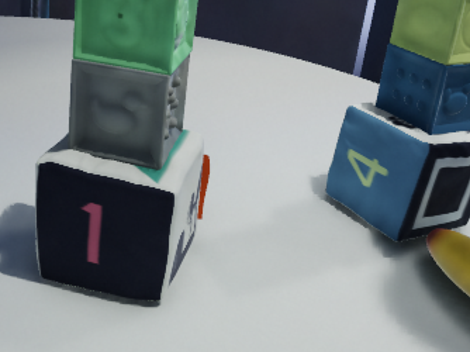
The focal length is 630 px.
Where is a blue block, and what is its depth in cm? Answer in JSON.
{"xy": [417, 90], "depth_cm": 45.0}
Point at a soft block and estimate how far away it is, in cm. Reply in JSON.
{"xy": [90, 231], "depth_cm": 34.5}
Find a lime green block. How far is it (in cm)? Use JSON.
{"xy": [424, 20], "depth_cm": 43.8}
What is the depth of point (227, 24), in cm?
167.0
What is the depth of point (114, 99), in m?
0.34
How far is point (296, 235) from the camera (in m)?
0.45
